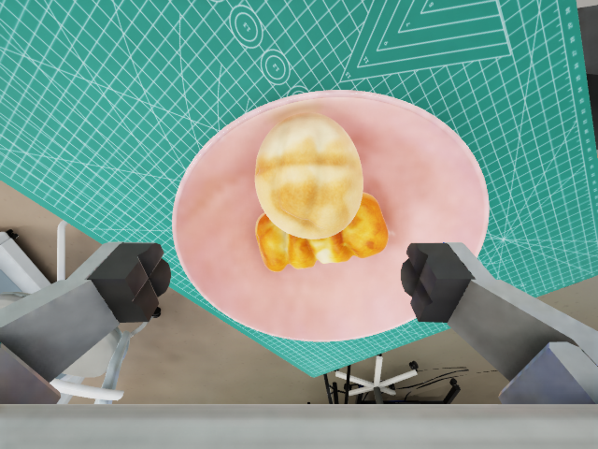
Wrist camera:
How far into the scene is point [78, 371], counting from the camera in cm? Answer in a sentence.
From where the picture was taken, point [78, 371] is about 109.0cm away.
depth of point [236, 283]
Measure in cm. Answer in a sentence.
Seen from the camera, point [236, 283] lies at a depth of 22.4cm.
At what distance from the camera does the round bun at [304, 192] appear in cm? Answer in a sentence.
The range from the camera to the round bun at [304, 192] is 14.4cm.
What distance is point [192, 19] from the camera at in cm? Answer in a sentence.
The estimated depth of point [192, 19] from the camera is 17.3cm.
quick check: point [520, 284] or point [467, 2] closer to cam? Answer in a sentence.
Of point [520, 284] and point [467, 2], the shallower in depth is point [467, 2].
